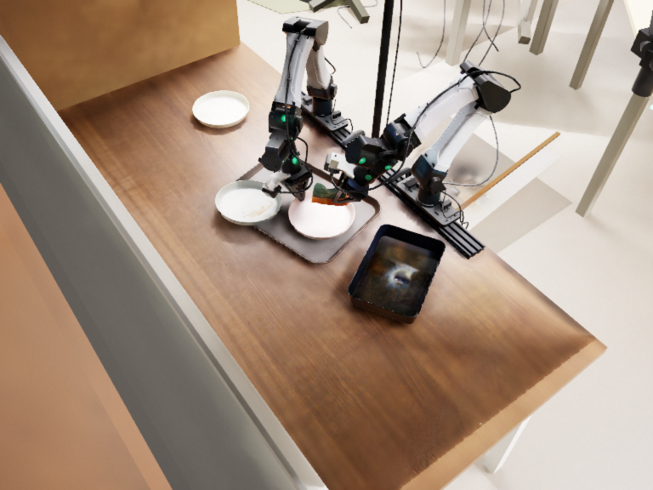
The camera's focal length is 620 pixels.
If you measured straight from pixel (x=318, y=316) to the black container at (x=399, y=261) with a ruler, what would you get? Round it.

around 0.3 metres

What is the distance between the camera and the white plate at (x=219, y=110)? Round it.

around 2.1 metres

Is pixel (x=258, y=348) at a shallower depth than the pale green plate at (x=241, y=207)? Reply YES or NO.

YES

Find the depth of the black container at (x=399, y=261). Round it.

around 1.6 metres

Which is farther out, pixel (x=445, y=424) or pixel (x=161, y=47)?

pixel (x=161, y=47)

what is distance of pixel (x=127, y=4) to the camera
Round it.

around 2.0 metres

How far does the camera sit from pixel (x=307, y=444)? Round it.

around 1.3 metres

